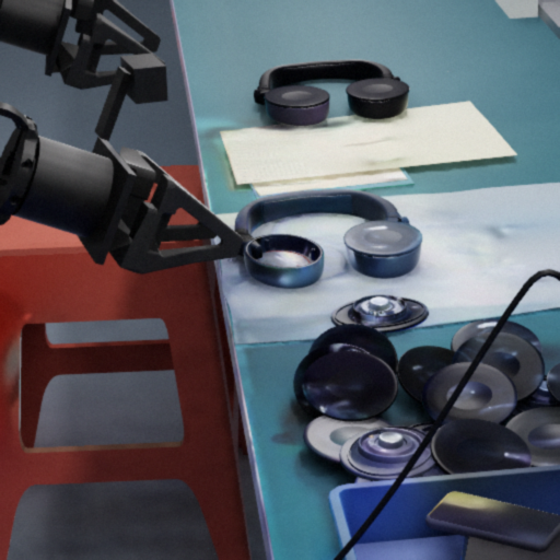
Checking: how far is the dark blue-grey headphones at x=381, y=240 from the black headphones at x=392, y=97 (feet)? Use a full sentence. The segment joining the dark blue-grey headphones at x=381, y=240 and the black headphones at x=392, y=97 has a length of 1.3 ft.
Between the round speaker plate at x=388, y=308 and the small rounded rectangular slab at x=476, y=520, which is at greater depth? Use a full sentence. Comparing how far the round speaker plate at x=388, y=308 and the small rounded rectangular slab at x=476, y=520 are from the camera, the farther is the round speaker plate.
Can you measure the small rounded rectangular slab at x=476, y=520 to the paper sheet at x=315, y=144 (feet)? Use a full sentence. In the real scene, the small rounded rectangular slab at x=476, y=520 and the paper sheet at x=315, y=144 are separated by 2.7 ft, point to point.
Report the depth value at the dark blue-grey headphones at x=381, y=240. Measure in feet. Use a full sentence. The dark blue-grey headphones at x=381, y=240 lies at roughly 5.4 ft from the camera.
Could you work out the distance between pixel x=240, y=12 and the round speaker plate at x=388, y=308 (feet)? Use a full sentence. Pixel x=240, y=12 and the round speaker plate at x=388, y=308 are 3.3 ft apart.
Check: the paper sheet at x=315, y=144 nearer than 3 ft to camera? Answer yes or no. No
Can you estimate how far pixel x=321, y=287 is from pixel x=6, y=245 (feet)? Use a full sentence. Measured in 3D, the distance from pixel x=6, y=245 to pixel x=321, y=287 is 2.7 ft.
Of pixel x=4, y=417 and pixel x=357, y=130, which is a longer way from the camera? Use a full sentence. Comparing pixel x=357, y=130 and pixel x=4, y=417, the more distant object is pixel x=4, y=417.
